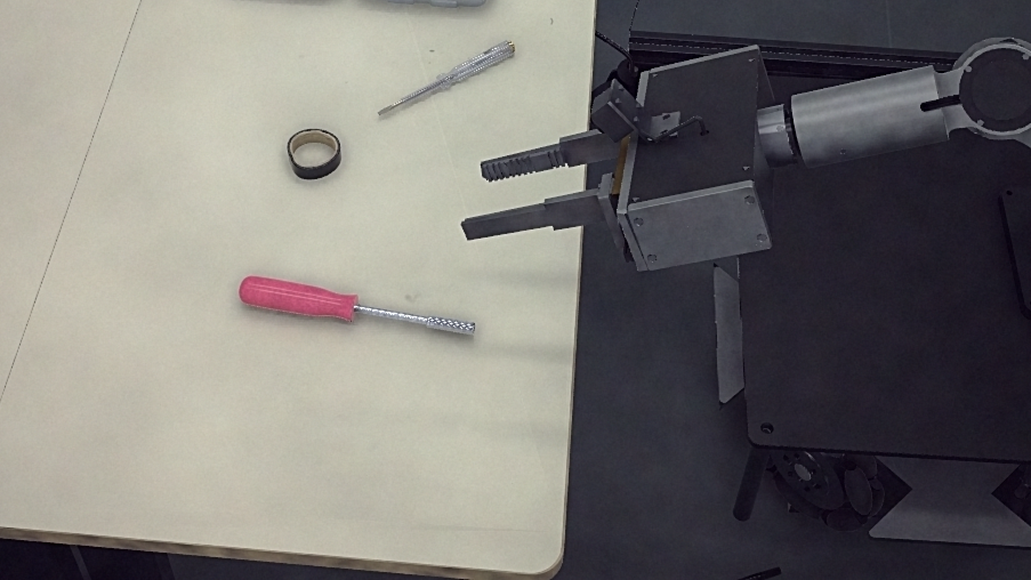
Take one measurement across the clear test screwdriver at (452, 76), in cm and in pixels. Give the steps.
True size ≈ 13.2 cm
Edge pixels: (378, 114), (513, 45)
Size in pixels = √((513 - 378)² + (114 - 45)²) = 152 px
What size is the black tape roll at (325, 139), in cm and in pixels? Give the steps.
True size ≈ 4.0 cm
Edge pixels: (289, 157), (340, 149)
Size in pixels = √((340 - 289)² + (157 - 149)²) = 52 px
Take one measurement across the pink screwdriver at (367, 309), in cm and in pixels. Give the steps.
True size ≈ 17.3 cm
Edge pixels: (238, 288), (474, 327)
Size in pixels = √((474 - 238)² + (327 - 288)²) = 239 px
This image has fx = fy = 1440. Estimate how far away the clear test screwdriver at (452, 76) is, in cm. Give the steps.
Depth = focal length · true size / size in pixels = 1440 · 13.2 / 152 = 125.1 cm
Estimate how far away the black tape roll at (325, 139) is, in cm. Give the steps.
Depth = focal length · true size / size in pixels = 1440 · 4.0 / 52 = 110.8 cm
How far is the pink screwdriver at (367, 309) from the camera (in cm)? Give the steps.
Depth = focal length · true size / size in pixels = 1440 · 17.3 / 239 = 104.2 cm
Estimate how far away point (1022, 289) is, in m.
1.518
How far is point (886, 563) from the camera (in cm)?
169.2
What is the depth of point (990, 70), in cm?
79.7
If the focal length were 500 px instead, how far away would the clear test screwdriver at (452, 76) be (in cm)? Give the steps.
Depth = focal length · true size / size in pixels = 500 · 13.2 / 152 = 43.4 cm
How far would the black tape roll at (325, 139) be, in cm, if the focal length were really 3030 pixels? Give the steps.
Depth = focal length · true size / size in pixels = 3030 · 4.0 / 52 = 233.1 cm
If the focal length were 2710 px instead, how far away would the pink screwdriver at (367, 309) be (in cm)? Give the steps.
Depth = focal length · true size / size in pixels = 2710 · 17.3 / 239 = 196.2 cm
